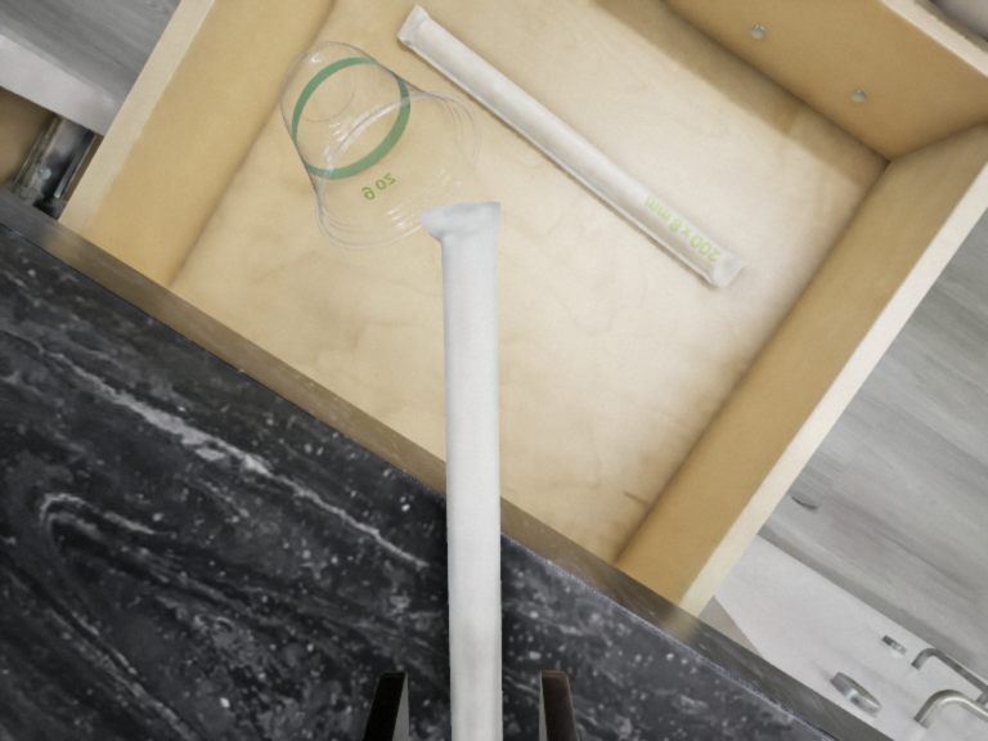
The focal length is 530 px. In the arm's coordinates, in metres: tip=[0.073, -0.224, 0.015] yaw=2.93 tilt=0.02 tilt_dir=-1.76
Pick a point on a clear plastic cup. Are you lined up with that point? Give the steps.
Clear plastic cup: at (328, 112)
Going straight down, the gripper lands at: (477, 643)
Error right in the picture ≈ -0.068 m
Error up in the picture ≈ 0.195 m
Picture right, in the arm's axes = (cos(yaw), sin(yaw)) = (cos(2.93), sin(2.93)) = (-0.978, 0.210)
Picture up, in the arm's axes = (-sin(yaw), cos(yaw)) = (-0.210, -0.978)
Move = error right × picture right + error up × picture up = -0.068 × (-0.978, 0.210) + 0.195 × (-0.210, -0.978) = (0.026, -0.205) m
New position = tip + move = (0.073, -0.224) + (0.026, -0.205) = (0.099, -0.429) m
Length of the move = √(0.026² + (-0.205)²) = 0.207 m
Lined up (within 0.02 m)? 0.207 ≥ 0.02, so no
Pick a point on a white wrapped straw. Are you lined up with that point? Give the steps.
White wrapped straw: at (461, 224)
Going straight down, the gripper lands at: (477, 643)
Error right in the picture ≈ -0.005 m
Error up in the picture ≈ 0.131 m
Picture right, in the arm's axes = (cos(yaw), sin(yaw)) = (cos(2.93), sin(2.93)) = (-0.978, 0.210)
Picture up, in the arm's axes = (-sin(yaw), cos(yaw)) = (-0.210, -0.978)
Move = error right × picture right + error up × picture up = -0.005 × (-0.978, 0.210) + 0.131 × (-0.210, -0.978) = (-0.023, -0.129) m
New position = tip + move = (0.073, -0.224) + (-0.023, -0.129) = (0.050, -0.353) m
Length of the move = √((-0.023)² + (-0.129)²) = 0.131 m
Lined up (within 0.02 m)? 0.131 ≥ 0.02, so no
